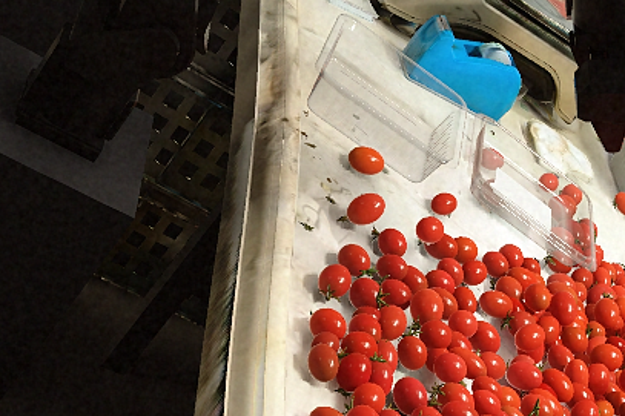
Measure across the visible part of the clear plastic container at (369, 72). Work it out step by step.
True size ≈ 34.6 cm
Edges: (319, 55), (595, 252)
Apparent size = √((595 - 319)² + (252 - 55)²) = 339 px
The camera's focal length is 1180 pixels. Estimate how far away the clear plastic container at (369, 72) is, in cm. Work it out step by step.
Distance = focal length × true size / apparent size = 1180 × 34.6 / 339 = 120.4 cm
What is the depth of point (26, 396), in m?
1.745
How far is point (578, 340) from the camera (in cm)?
109.5
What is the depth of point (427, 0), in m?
1.415
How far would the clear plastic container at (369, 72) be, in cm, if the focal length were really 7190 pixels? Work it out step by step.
Distance = focal length × true size / apparent size = 7190 × 34.6 / 339 = 733.8 cm
